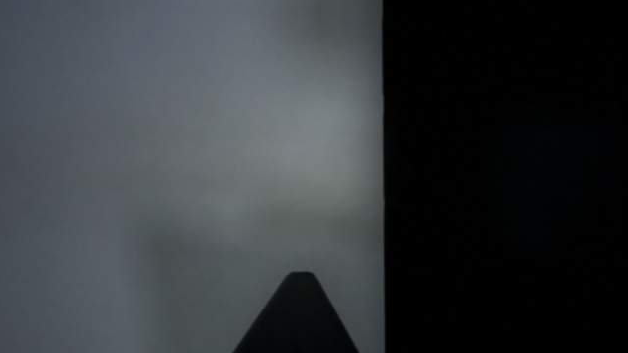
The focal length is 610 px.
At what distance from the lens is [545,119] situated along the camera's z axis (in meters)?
0.072

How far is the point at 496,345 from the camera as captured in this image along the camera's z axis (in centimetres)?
8.6

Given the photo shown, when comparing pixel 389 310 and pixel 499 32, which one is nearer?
pixel 499 32

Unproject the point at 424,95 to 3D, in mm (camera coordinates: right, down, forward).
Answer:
(14, -10, 76)

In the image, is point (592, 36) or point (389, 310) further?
point (389, 310)

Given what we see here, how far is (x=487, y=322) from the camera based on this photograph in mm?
85

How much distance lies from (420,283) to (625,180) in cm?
3.0

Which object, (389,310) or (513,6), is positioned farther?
(389,310)

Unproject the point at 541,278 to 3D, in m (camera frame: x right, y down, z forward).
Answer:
(0.030, 0.013, 0.080)

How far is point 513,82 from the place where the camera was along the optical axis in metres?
0.072

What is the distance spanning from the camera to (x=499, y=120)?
0.242 feet

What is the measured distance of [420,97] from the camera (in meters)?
0.076

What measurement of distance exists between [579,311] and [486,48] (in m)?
0.036

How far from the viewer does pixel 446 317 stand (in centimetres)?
8.7

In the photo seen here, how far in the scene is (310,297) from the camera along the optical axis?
0.086 meters

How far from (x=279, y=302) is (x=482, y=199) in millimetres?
31

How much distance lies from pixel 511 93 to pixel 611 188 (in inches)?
0.64

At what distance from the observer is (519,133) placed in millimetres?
74

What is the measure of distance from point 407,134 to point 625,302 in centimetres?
3.4

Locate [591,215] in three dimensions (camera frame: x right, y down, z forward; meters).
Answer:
(0.034, 0.005, 0.074)
